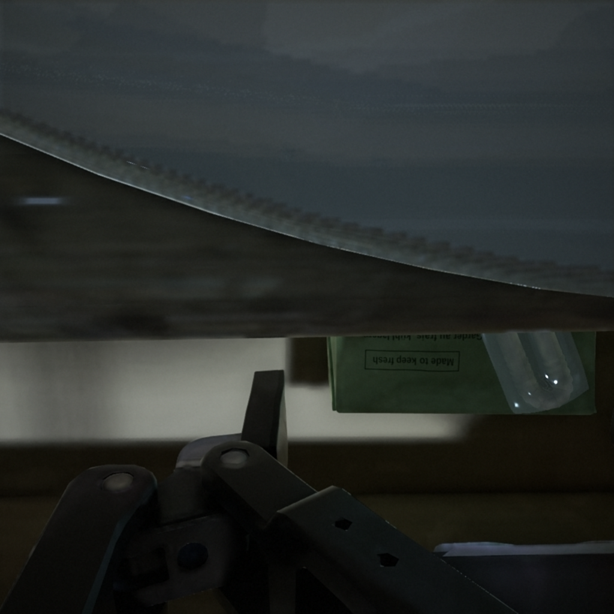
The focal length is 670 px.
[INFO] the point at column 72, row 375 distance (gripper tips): 107 millimeters
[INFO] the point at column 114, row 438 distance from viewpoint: 201 millimeters
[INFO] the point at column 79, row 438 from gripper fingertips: 108 millimeters
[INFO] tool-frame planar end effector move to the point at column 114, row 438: left by 91 millimeters, then down by 27 millimeters
